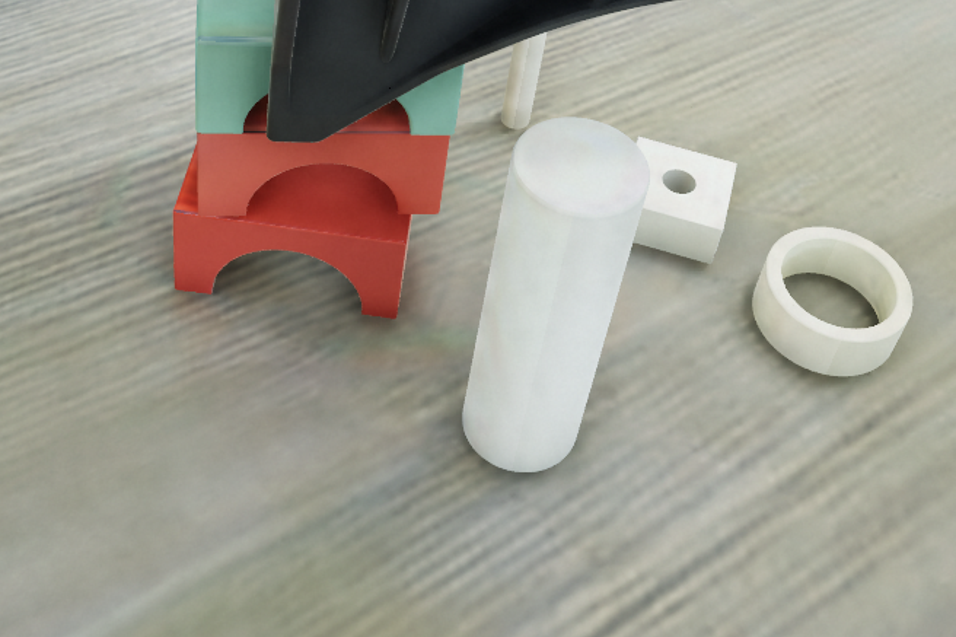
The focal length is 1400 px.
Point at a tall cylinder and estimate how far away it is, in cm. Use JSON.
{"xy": [547, 319], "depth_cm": 29.8}
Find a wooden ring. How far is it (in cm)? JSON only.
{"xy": [799, 327], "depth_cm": 36.6}
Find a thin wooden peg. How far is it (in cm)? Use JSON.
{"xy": [512, 115], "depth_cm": 42.3}
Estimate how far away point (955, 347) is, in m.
0.386
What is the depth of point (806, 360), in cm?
37.1
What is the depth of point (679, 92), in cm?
45.0
